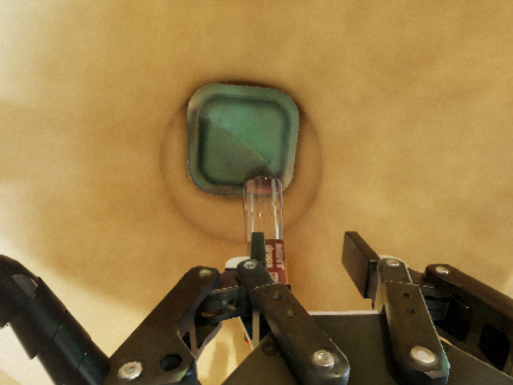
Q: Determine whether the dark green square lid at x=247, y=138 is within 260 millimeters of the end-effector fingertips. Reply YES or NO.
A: YES
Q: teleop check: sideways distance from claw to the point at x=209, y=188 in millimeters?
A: Left 68 millimeters
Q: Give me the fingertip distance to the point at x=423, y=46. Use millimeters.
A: 125 millimeters
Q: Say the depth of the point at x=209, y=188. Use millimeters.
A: 252 millimeters
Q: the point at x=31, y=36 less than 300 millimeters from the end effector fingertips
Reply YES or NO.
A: YES
